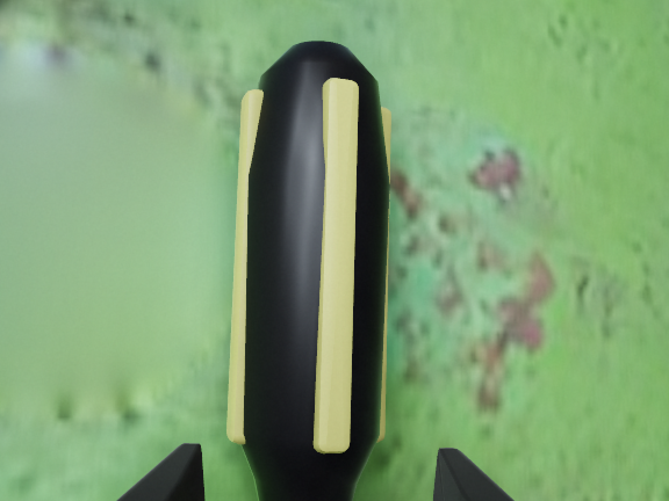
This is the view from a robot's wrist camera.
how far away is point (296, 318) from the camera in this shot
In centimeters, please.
About 11.7cm.
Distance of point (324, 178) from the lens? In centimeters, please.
About 12.0cm.
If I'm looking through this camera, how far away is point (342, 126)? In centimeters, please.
About 12.1cm.
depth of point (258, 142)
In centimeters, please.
About 12.5cm.
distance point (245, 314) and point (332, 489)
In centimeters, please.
About 3.2cm.
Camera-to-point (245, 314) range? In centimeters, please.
About 12.3cm.
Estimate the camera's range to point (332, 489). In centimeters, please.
About 11.9cm.
